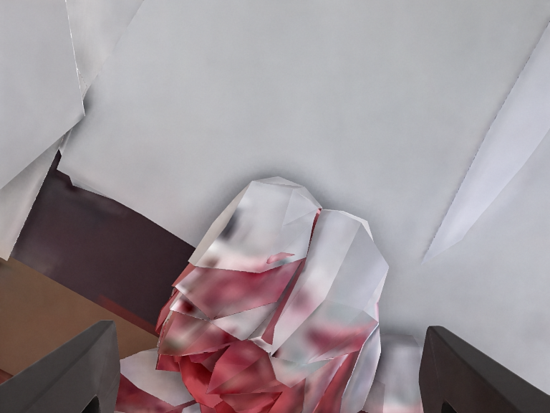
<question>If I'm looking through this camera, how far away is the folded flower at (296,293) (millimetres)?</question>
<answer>108mm</answer>
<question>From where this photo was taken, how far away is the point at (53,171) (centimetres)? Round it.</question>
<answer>14cm</answer>
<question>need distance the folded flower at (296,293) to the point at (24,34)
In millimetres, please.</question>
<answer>70mm</answer>
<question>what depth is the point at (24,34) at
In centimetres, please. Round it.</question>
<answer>11cm</answer>
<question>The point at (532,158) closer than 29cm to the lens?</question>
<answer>yes</answer>
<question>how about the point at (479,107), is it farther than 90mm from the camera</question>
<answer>yes</answer>
